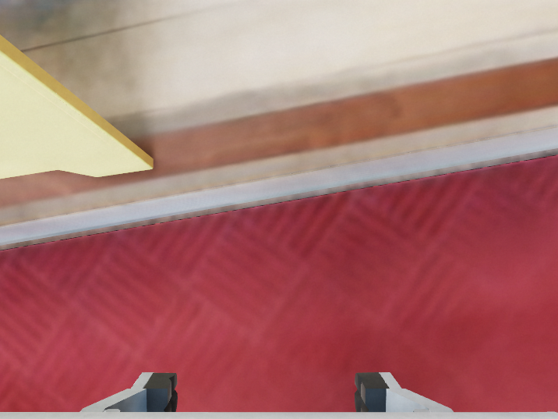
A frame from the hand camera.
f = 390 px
The remaining forward travel before the fingers are even with the spot at pixel 217,51 is 10.7 in.
Relative to my fingers, the spot at pixel 245,225 is on my left.
To reach the spot at pixel 217,51, the hand has to go left.
Distance from the fingertips to the spot at pixel 357,346: 15.3 in.
For pointing at the spot at pixel 245,225, the required shift in the wrist image is up.
